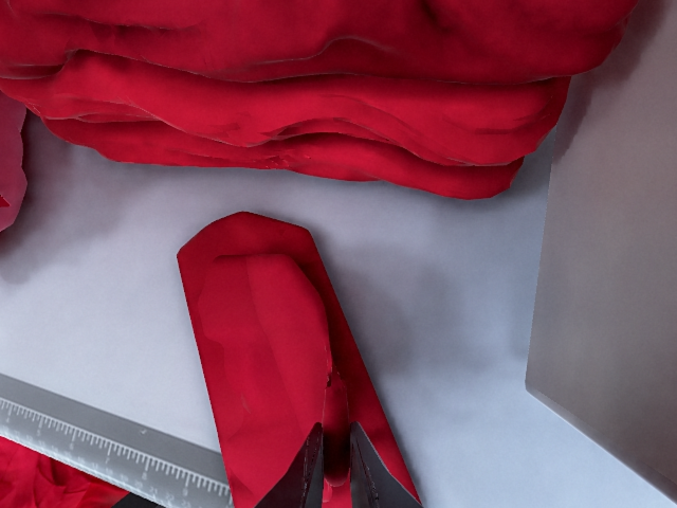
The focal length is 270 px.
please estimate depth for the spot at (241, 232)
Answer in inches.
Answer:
Around 5.6in.
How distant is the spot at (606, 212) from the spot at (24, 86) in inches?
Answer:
That's roughly 9.6in.
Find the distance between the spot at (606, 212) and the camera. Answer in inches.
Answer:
Around 3.0in.
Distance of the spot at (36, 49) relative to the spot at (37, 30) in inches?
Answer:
I get 0.4in.
